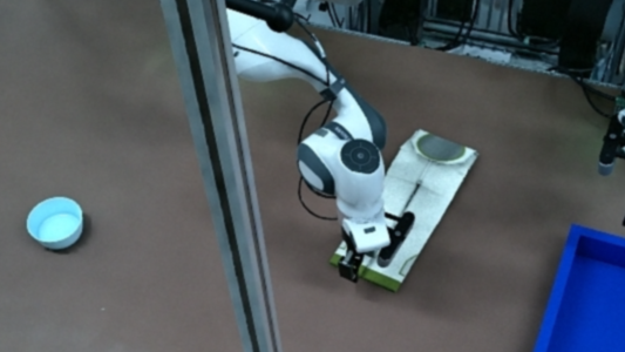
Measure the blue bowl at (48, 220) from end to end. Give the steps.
Real span ≈ 11.7 cm
Edge pixels: (26, 222), (82, 222)
Span in pixels = 82 - 26 = 56 px
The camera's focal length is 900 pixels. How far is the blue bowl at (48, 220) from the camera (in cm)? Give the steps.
Distance from the camera = focal length · real span / span in pixels = 900 · 11.7 / 56 = 188.0 cm
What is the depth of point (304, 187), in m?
2.02
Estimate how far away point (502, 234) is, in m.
1.93
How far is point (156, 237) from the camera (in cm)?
196.9
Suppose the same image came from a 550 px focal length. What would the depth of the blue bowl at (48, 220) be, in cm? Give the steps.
Distance from the camera = focal length · real span / span in pixels = 550 · 11.7 / 56 = 114.9 cm
